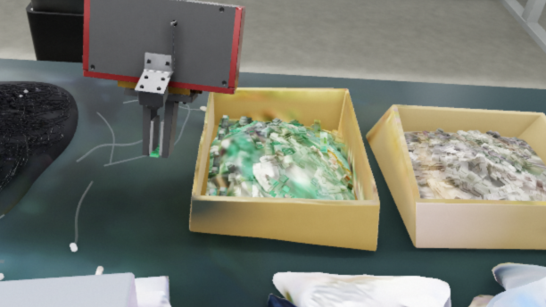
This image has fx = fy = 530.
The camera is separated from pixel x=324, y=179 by sixty-two centimetres.
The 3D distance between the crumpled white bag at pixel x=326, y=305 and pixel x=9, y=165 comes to forty-one centimetres.
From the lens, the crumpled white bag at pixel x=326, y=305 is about fifty centimetres away.
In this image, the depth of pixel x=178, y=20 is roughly fifty centimetres.
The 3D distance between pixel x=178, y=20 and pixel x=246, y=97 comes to twenty-three centimetres.
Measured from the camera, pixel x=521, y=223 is fifty-nine centimetres away.
